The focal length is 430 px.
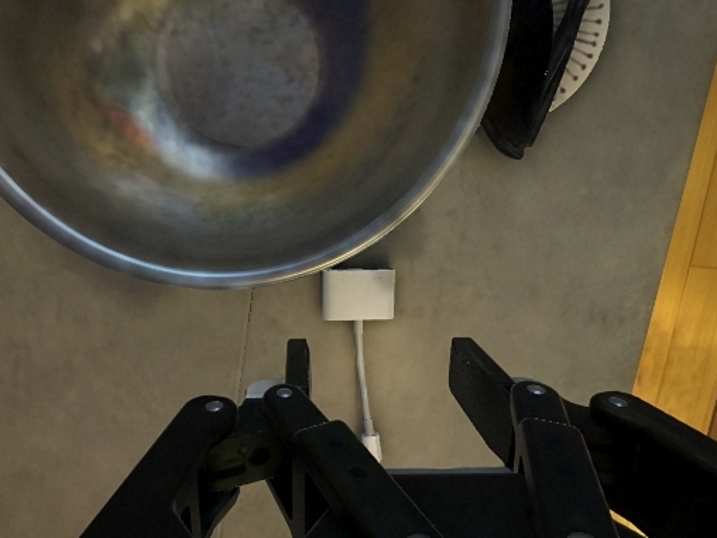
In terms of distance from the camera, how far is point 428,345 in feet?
0.81

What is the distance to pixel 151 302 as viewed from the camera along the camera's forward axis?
0.708 ft

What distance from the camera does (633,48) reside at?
0.24m

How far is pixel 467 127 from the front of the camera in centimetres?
15.3

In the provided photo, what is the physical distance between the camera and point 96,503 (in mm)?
228

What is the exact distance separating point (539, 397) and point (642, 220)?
178 mm

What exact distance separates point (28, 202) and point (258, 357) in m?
0.13

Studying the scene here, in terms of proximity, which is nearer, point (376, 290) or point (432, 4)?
point (432, 4)

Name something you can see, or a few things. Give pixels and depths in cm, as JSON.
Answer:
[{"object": "white dongle", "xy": [350, 287], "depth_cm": 22.3}]

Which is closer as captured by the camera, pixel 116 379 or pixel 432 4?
pixel 432 4

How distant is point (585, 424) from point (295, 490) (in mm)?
77

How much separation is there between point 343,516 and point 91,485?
22.5cm

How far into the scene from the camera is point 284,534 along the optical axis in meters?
0.25

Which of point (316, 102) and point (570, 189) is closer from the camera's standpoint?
point (316, 102)

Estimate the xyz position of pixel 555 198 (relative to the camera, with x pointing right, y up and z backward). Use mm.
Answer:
(102, 38, -244)

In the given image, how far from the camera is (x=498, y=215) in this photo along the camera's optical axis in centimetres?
24.0

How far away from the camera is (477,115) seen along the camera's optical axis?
15.2 centimetres

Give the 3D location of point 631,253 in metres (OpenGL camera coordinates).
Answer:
(0.146, 0.009, -0.256)
